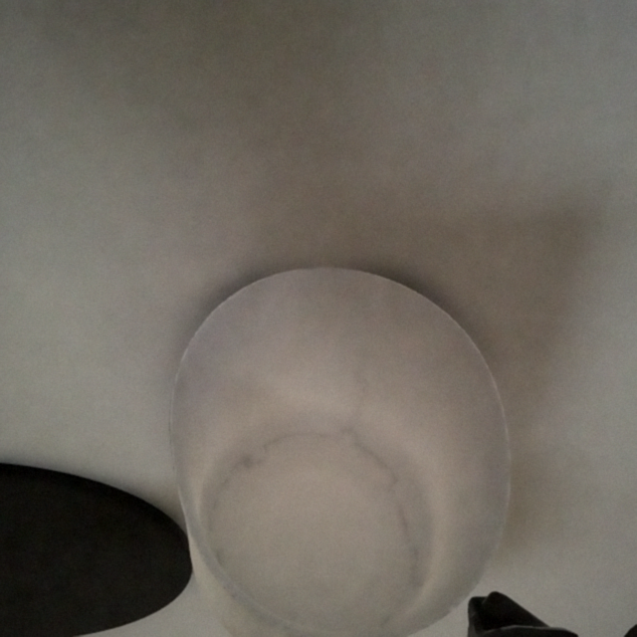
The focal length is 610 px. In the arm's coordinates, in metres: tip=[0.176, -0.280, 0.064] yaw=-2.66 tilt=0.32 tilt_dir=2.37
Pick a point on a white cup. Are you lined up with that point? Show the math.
White cup: at (320, 416)
Spot straight below the gripper: (345, 372)
Error right in the image: about -0.005 m
Error up in the image: about -0.019 m
Image right, in the arm's axes = (cos(yaw), sin(yaw)) = (cos(-2.66), sin(-2.66)) = (-0.886, -0.463)
Image up, in the arm's axes = (-sin(yaw), cos(yaw)) = (0.463, -0.886)
Move = error right * image right + error up * image up = -0.005 * (-0.886, -0.463) + (-0.019) * (0.463, -0.886) = (-0.004, 0.019) m
New position = tip + move = (0.176, -0.280) + (-0.004, 0.019) = (0.172, -0.261) m
Distance to move = sqrt((-0.004)^2 + 0.019^2) = 0.019 m
Lined up (within 0.02 m)? 0.019 < 0.02, so yes
